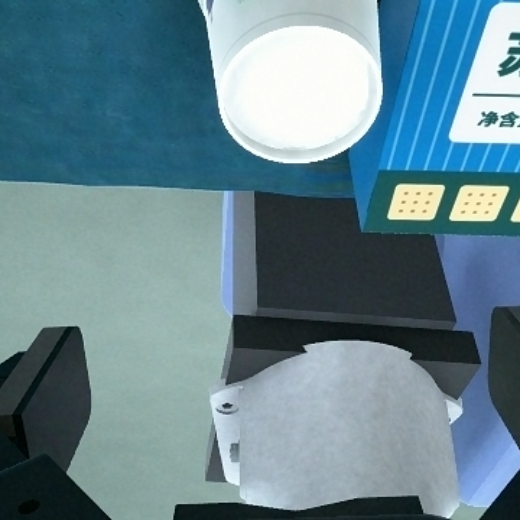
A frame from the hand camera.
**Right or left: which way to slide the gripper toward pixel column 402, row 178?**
right

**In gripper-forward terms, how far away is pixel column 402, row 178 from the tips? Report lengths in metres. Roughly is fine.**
0.16 m

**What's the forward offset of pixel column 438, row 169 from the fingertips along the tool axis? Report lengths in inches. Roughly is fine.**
6 in

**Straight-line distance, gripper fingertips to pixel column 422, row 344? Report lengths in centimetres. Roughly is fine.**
35 cm

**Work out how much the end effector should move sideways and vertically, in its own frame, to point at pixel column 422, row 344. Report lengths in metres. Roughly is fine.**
right by 0.11 m, down by 0.15 m

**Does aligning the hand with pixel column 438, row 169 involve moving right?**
yes

